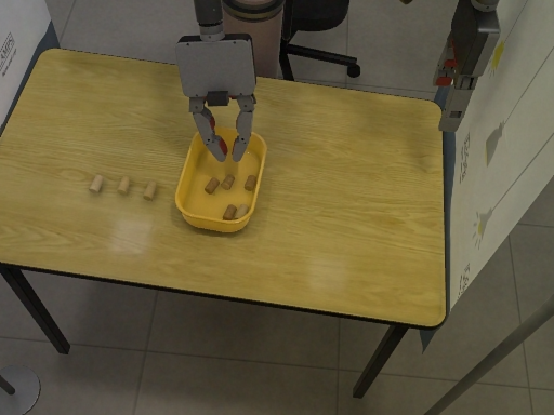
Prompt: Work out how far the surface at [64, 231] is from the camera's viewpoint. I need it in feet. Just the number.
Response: 4.3

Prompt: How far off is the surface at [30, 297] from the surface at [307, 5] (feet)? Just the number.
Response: 4.2

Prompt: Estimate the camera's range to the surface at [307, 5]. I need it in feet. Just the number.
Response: 6.9

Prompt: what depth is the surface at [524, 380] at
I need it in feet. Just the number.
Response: 6.4

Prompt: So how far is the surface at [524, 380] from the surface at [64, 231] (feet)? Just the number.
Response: 4.8

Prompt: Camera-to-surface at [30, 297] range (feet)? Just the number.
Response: 5.1

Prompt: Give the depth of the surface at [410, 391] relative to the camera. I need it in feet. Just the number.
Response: 6.3

